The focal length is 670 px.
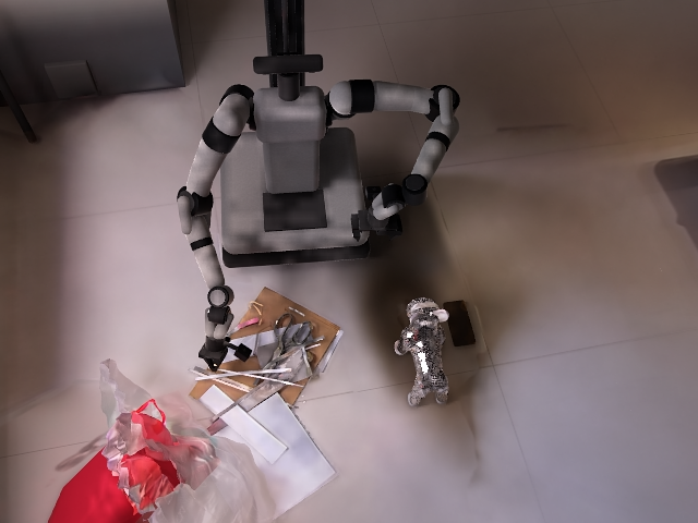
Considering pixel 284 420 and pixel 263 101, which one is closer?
pixel 263 101

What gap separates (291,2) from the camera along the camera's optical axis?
1.678 m

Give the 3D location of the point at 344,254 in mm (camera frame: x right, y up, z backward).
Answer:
(-16, 23, -2202)

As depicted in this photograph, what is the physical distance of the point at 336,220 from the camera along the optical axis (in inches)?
84.48

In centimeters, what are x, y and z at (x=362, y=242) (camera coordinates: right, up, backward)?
(4.4, 6.2, -216.6)

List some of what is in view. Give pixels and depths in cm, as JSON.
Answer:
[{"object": "dark phone", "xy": [465, 332], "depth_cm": 216.6}, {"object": "clear plastic bag", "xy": [236, 484], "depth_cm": 182.1}, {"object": "white paper sheet", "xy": [304, 479], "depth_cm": 191.4}, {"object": "brown cardboard sheet", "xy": [274, 306], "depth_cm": 218.0}]

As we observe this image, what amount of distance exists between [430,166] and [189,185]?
67.0 cm

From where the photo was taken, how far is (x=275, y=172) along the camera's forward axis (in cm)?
205.7

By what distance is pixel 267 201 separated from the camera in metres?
2.162

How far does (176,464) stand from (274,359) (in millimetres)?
434

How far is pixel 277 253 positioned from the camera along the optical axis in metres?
2.175

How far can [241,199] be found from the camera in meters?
2.167

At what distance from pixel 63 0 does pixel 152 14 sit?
0.284 meters

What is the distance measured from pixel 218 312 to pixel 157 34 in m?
1.130

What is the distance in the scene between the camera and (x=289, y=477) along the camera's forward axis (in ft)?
6.280

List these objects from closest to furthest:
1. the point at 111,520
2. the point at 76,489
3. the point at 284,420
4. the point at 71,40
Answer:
the point at 111,520 → the point at 76,489 → the point at 284,420 → the point at 71,40

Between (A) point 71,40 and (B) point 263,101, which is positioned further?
(A) point 71,40

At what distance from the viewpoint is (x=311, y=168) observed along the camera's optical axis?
2.058 m
